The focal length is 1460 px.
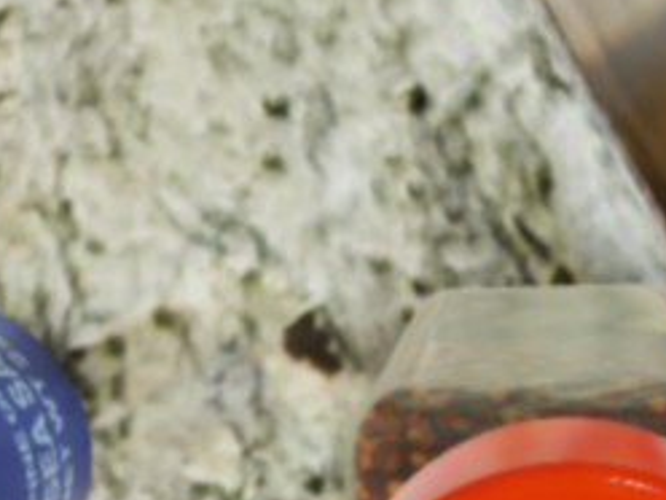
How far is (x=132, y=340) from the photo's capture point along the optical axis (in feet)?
1.015

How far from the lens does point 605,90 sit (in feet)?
3.742

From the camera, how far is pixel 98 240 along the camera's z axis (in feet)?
1.010

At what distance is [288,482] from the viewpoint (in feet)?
1.011

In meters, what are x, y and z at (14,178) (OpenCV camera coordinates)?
(-0.064, -0.014, 0.309)

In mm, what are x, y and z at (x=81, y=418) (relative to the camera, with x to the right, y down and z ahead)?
(-51, 34, 307)

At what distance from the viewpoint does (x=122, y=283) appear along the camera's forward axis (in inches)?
12.14

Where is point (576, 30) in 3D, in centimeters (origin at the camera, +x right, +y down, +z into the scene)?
(18.9, -17.1, 113.9)

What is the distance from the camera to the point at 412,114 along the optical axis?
29.6 centimetres

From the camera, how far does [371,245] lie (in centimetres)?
30.0

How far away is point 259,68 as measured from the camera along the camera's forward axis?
0.300 m

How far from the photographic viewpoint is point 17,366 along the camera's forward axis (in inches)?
11.47
